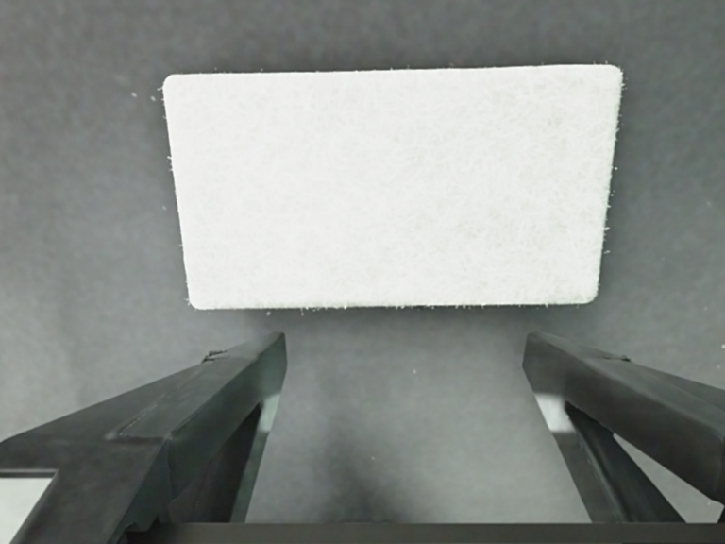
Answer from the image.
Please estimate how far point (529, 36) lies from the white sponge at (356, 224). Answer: 7.2 cm
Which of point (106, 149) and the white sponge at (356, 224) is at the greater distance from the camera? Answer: point (106, 149)
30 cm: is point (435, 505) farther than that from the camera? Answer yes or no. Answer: no
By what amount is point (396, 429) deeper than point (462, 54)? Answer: 3.6 cm
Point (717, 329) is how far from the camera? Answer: 17.8 cm
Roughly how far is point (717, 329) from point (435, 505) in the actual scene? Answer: 11.2 cm
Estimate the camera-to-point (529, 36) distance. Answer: 15.0 cm
